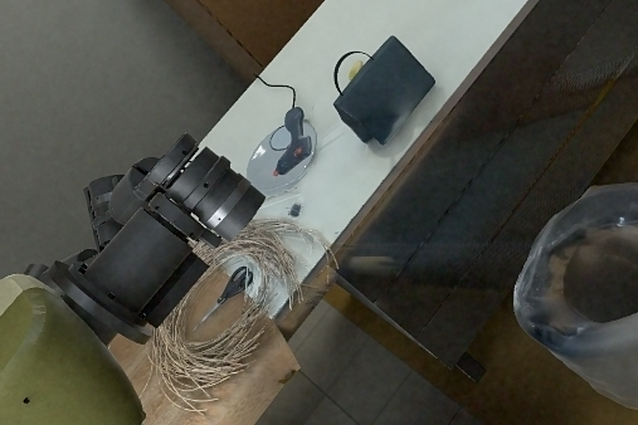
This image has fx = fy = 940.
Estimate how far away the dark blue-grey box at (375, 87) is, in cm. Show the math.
Real size ≈ 20.5 cm
Opposite edges: (342, 121), (411, 52)
Size in the image = √((411 − 342)² + (121 − 52)²) = 98 px
Distance = focal length × real size ÷ size in the image = 940 × 20.5 ÷ 98 = 196.6 cm
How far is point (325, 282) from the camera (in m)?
1.919
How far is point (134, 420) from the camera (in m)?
1.288
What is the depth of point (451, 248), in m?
2.121
